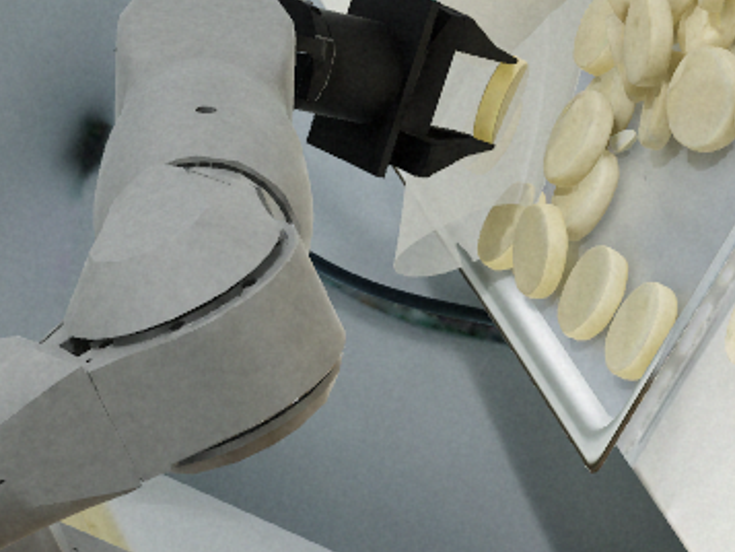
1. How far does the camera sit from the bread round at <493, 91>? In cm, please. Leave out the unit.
270
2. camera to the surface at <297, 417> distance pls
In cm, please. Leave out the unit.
214
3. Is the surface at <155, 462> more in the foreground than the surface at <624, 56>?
yes
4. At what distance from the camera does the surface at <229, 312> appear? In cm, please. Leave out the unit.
211
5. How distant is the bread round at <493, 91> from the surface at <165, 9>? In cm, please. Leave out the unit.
29
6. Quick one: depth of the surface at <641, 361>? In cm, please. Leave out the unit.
252
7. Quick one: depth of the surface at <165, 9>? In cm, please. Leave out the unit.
247
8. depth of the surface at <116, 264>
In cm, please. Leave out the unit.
213
